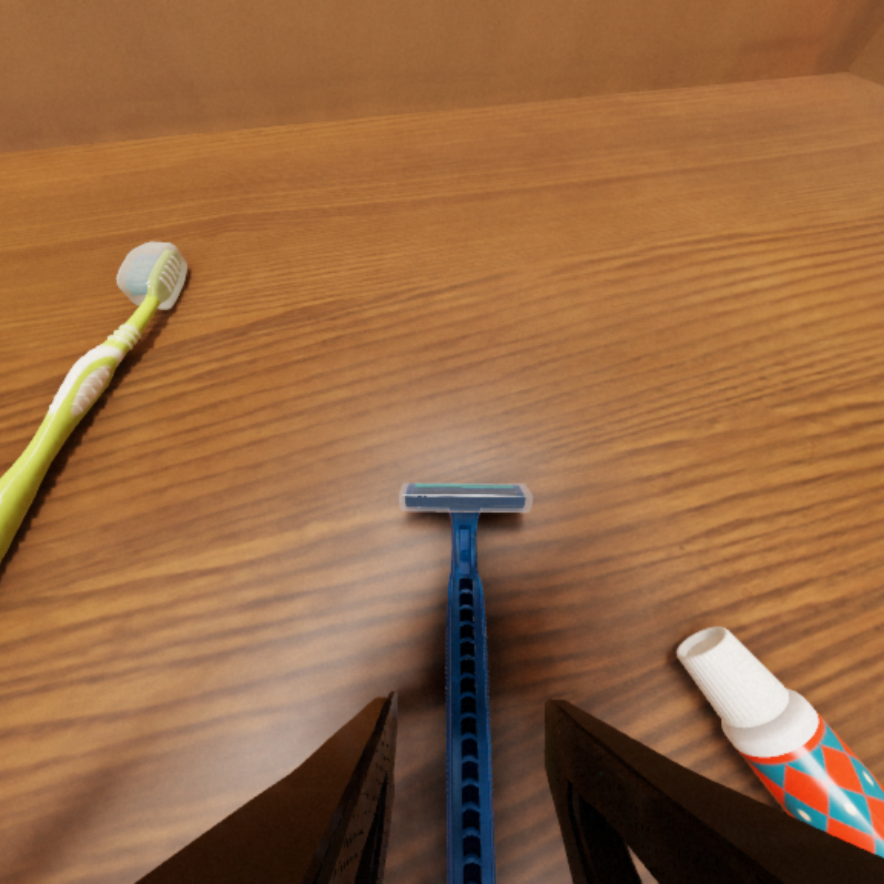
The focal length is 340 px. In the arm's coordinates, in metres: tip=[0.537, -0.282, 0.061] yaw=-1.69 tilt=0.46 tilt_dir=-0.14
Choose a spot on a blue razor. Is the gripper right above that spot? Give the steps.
Blue razor: at (473, 858)
Spot straight below the gripper: (458, 708)
Offset right in the picture ≈ 0.002 m
Offset up in the picture ≈ -0.028 m
Picture right, in the arm's axes = (cos(yaw), sin(yaw)) = (cos(-1.69), sin(-1.69)) = (-0.119, -0.993)
Picture up, in the arm's axes = (-sin(yaw), cos(yaw)) = (0.993, -0.119)
Move = offset right · picture right + offset up · picture up = 0.002 · (-0.119, -0.993) + (-0.028) · (0.993, -0.119) = (-0.028, 0.001) m
Goal = tip + move = (0.537, -0.282) + (-0.028, 0.001) = (0.509, -0.281) m
Distance to move = √((-0.028)² + 0.001²) = 0.028 m
Lined up (within 0.02 m)? 0.028 ≥ 0.02, so no
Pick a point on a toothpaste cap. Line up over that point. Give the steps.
Toothpaste cap: at (751, 703)
Spot straight below the gripper: (458, 708)
Offset right in the picture ≈ 0.072 m
Offset up in the picture ≈ 0.003 m
Picture right, in the arm's axes = (cos(yaw), sin(yaw)) = (cos(-1.69), sin(-1.69)) = (-0.119, -0.993)
Picture up, in the arm's axes = (-sin(yaw), cos(yaw)) = (0.993, -0.119)
Move = offset right · picture right + offset up · picture up = 0.072 · (-0.119, -0.993) + 0.003 · (0.993, -0.119) = (-0.006, -0.072) m
Goal = tip + move = (0.537, -0.282) + (-0.006, -0.072) = (0.531, -0.354) m
Distance to move = √((-0.006)² + (-0.072)²) = 0.072 m
Lined up before moving (within 0.02 m)? 0.072 ≥ 0.02, so no
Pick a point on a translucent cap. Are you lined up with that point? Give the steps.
Translucent cap: at (143, 266)
Spot straight below the gripper: (458, 708)
Offset right in the picture ≈ -0.150 m
Offset up in the picture ≈ 0.174 m
Picture right, in the arm's axes = (cos(yaw), sin(yaw)) = (cos(-1.69), sin(-1.69)) = (-0.119, -0.993)
Picture up, in the arm's axes = (-sin(yaw), cos(yaw)) = (0.993, -0.119)
Move = offset right · picture right + offset up · picture up = -0.150 · (-0.119, -0.993) + 0.174 · (0.993, -0.119) = (0.191, 0.128) m
Goal = tip + move = (0.537, -0.282) + (0.191, 0.128) = (0.728, -0.154) m
Distance to move = √(0.191² + 0.128²) = 0.230 m
Lined up (within 0.02 m)? 0.230 ≥ 0.02, so no
